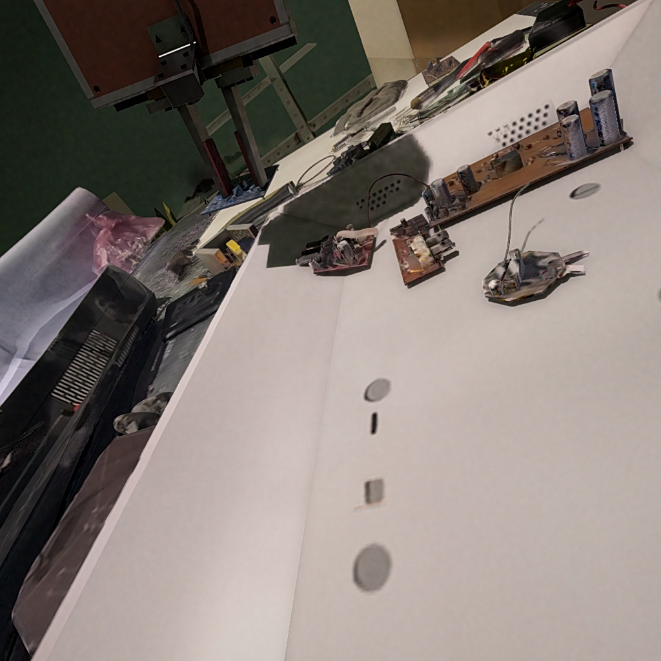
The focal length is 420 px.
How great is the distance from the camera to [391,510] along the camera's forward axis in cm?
18.4

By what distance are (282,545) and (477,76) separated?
65.6 cm

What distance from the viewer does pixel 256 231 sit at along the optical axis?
0.566 meters

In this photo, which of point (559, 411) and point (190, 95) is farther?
point (190, 95)

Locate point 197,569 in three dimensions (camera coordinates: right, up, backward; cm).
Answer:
(-6.0, -10.8, -18.9)

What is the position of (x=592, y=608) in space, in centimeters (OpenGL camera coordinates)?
(7.9, -8.3, -12.5)

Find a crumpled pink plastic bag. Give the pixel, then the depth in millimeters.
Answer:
(117, 238), 1024 millimeters

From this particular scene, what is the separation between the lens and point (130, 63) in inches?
11.13

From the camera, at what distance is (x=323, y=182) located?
481mm

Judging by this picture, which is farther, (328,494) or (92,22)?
(92,22)

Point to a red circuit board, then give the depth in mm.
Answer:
(357, 248), 386 mm

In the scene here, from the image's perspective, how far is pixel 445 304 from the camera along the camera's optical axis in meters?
0.271

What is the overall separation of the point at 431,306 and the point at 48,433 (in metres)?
0.369

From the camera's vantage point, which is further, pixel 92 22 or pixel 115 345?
pixel 115 345

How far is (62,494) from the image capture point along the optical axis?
1.069 ft

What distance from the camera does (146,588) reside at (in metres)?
0.183

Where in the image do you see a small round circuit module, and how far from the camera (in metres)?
[521, 268], 0.240 metres

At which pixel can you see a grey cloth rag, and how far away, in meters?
[386,91], 0.846 meters

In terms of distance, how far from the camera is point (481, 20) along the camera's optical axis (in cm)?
127.6

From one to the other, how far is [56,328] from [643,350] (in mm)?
1079

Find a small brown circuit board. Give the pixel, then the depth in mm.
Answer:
[418,244], 309 mm

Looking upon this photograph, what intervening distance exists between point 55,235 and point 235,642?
1128 millimetres
